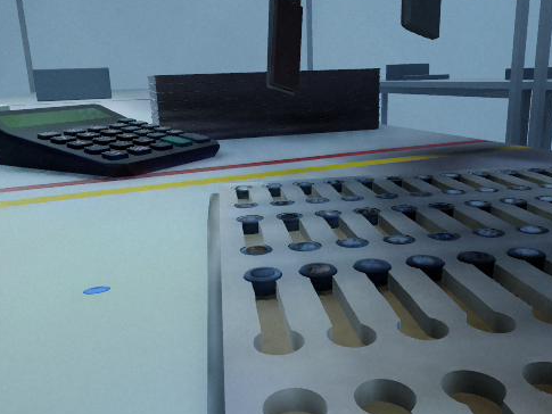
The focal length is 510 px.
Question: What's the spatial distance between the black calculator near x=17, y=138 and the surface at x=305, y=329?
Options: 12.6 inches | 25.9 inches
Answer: 12.6 inches

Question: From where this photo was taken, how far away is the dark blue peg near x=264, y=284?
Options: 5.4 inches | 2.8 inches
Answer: 5.4 inches

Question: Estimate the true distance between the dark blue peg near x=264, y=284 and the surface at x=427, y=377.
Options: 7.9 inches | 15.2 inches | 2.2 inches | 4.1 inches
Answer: 2.2 inches

